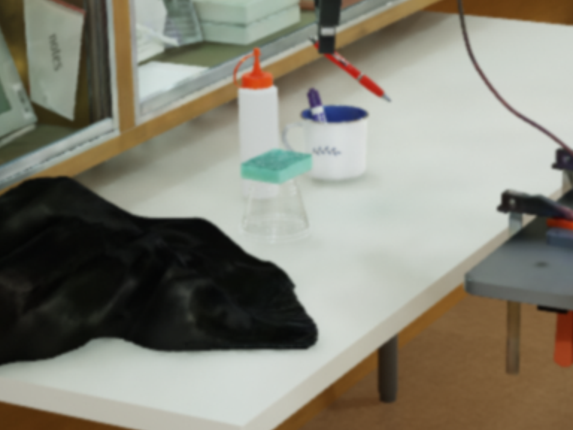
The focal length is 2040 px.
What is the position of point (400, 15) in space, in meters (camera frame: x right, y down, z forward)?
(0.196, -0.342, 3.493)

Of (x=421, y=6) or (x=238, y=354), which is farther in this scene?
(x=421, y=6)

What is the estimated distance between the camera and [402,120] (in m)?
3.178

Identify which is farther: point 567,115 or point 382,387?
point 382,387

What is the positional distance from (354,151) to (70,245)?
669 mm

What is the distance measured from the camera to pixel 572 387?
13.523 feet

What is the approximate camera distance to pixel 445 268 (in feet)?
8.292

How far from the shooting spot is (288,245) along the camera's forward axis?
2619mm

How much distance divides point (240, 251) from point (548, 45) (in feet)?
4.274

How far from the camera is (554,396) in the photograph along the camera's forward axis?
408.1 centimetres

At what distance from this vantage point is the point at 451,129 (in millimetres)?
3125

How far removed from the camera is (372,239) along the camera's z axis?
263.5 cm

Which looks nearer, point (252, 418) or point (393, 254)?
point (252, 418)

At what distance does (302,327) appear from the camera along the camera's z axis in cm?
230.5

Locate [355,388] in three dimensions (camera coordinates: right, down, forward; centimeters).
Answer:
(14.1, 35.4, 414.6)

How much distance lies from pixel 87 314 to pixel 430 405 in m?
1.865

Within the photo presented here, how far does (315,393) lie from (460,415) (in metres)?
1.816
